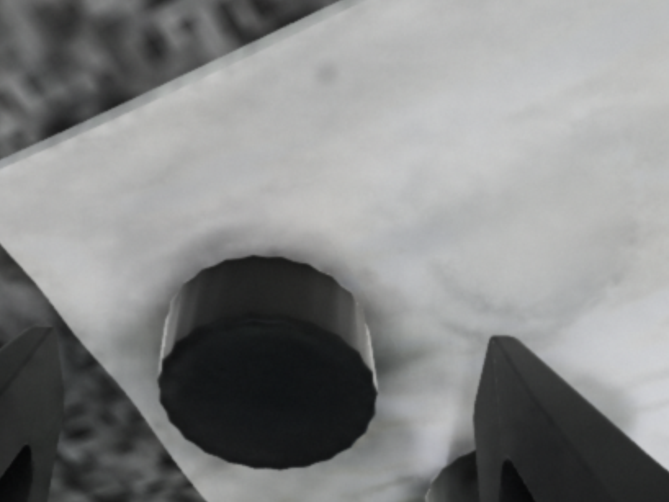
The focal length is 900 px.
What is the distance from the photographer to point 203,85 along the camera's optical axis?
0.318 feet

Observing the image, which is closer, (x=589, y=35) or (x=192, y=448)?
(x=589, y=35)

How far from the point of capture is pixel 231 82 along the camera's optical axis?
0.10m

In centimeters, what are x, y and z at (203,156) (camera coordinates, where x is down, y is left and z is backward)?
(-1.1, 1.5, -10.4)

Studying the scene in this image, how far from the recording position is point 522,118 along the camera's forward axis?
102 mm

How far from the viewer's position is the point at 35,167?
0.338ft

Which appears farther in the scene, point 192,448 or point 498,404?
point 192,448

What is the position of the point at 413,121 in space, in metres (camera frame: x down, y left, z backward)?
(-0.015, -0.009, -0.102)

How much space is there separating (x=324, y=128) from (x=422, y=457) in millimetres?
57

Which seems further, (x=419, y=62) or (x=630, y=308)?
(x=630, y=308)

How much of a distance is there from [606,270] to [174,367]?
55 mm

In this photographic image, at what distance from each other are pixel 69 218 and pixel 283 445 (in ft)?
0.13

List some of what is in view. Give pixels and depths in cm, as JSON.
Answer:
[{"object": "black vial cap", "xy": [283, 376], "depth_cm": 10.7}]

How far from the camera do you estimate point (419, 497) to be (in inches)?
5.55

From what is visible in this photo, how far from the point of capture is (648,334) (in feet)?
0.40

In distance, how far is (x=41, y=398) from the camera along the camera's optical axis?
0.10 m

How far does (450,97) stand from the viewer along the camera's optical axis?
0.329 ft
